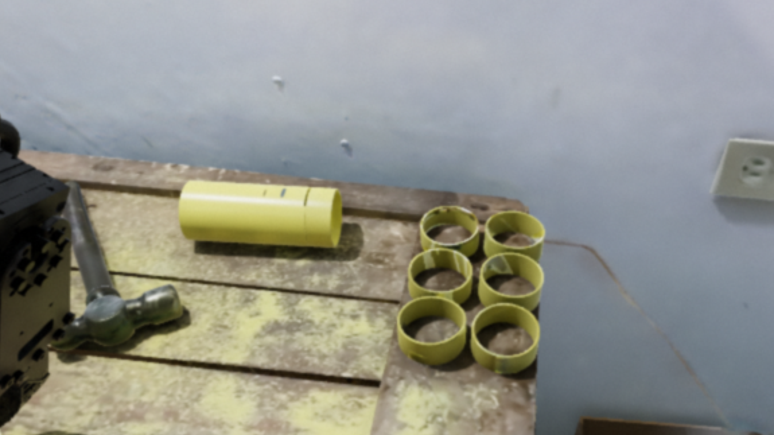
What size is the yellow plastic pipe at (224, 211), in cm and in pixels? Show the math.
Physical span ~ 10.4 cm
Opposite edges: (179, 209), (305, 216)
Span in pixels = sqrt((305 - 179)**2 + (216 - 209)**2) = 126 px
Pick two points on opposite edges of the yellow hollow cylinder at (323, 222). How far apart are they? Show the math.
Physical span ~ 5.0 cm
Opposite edges: (323, 188), (323, 247)
Span in pixels = 247 - 188 = 59 px
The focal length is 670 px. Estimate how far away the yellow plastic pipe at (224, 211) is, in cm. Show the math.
Depth = focal length * physical span / span in pixels = 670 * 10.4 / 126 = 55.3 cm
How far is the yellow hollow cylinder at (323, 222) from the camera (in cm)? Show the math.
Depth = focal length * physical span / span in pixels = 670 * 5.0 / 59 = 56.8 cm
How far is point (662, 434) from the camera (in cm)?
95.7
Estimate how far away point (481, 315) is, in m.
0.507
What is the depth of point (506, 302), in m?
0.520
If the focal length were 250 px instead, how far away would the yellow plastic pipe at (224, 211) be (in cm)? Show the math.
Depth = focal length * physical span / span in pixels = 250 * 10.4 / 126 = 20.6 cm
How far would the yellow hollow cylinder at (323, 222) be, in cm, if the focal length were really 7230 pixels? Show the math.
Depth = focal length * physical span / span in pixels = 7230 * 5.0 / 59 = 612.7 cm
